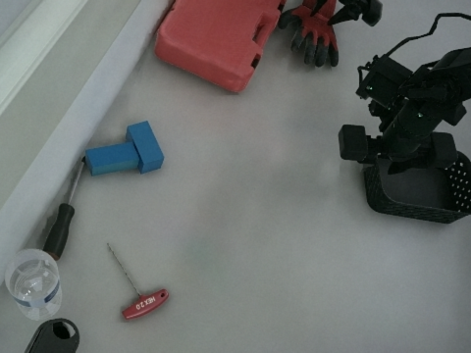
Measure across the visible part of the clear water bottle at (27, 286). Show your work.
Real size: about 6.1 cm
Edge pixels: (9, 292), (59, 278)
Size in pixels = sqrt((59 - 9)^2 + (292 - 278)^2) = 52 px
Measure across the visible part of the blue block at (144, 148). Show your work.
Real size: about 9.0 cm
Edge pixels: (134, 123), (154, 170)
Size in pixels = sqrt((154 - 134)^2 + (170 - 123)^2) = 51 px
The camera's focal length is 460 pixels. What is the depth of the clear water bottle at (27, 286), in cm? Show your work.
Distance = focal length * real size / size in pixels = 460 * 6.1 / 52 = 54.0 cm
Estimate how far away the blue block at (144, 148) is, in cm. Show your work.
Distance = focal length * real size / size in pixels = 460 * 9.0 / 51 = 81.2 cm
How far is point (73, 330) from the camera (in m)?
0.68
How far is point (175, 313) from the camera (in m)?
0.72
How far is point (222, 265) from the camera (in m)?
0.77
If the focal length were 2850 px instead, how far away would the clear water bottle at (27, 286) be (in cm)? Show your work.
Distance = focal length * real size / size in pixels = 2850 * 6.1 / 52 = 334.3 cm
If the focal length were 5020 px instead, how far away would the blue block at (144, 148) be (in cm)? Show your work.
Distance = focal length * real size / size in pixels = 5020 * 9.0 / 51 = 885.9 cm
